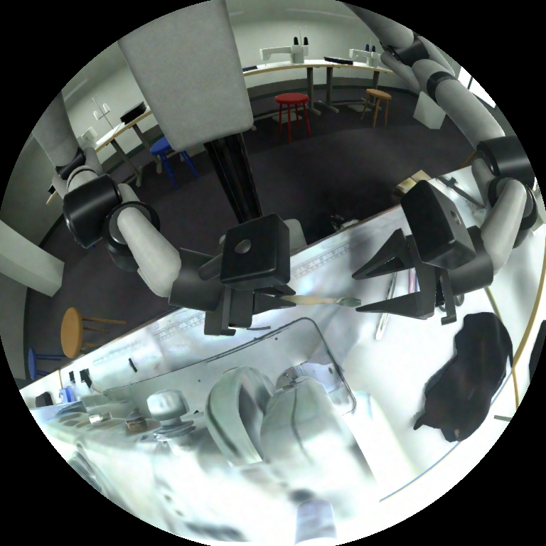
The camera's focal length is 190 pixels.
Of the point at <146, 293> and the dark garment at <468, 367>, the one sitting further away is the point at <146, 293>.
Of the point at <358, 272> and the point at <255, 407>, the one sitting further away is the point at <358, 272>.
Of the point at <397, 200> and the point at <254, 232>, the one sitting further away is the point at <397, 200>.
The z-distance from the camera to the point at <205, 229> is 1.33 m.
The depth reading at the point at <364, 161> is 1.44 m.
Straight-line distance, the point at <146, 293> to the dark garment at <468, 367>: 1.63 m.
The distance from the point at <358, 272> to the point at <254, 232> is 0.13 m.
